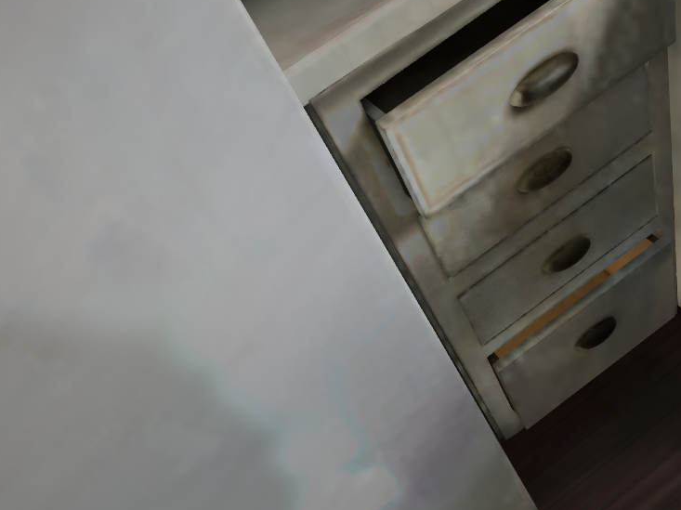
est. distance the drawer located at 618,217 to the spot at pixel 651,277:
0.152 m
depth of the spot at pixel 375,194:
0.637 m
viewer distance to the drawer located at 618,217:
0.850 m
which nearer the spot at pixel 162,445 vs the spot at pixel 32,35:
the spot at pixel 32,35
